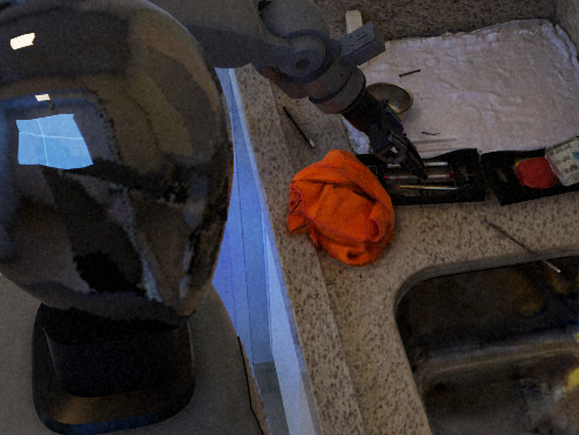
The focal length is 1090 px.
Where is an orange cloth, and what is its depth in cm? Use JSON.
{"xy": [316, 198], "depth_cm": 145.3}
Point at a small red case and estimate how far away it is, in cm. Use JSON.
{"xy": [537, 171], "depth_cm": 155.7}
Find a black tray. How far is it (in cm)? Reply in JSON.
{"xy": [475, 185], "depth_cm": 153.9}
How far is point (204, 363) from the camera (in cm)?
77.1
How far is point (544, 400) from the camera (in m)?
1.54
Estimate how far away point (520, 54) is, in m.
1.81
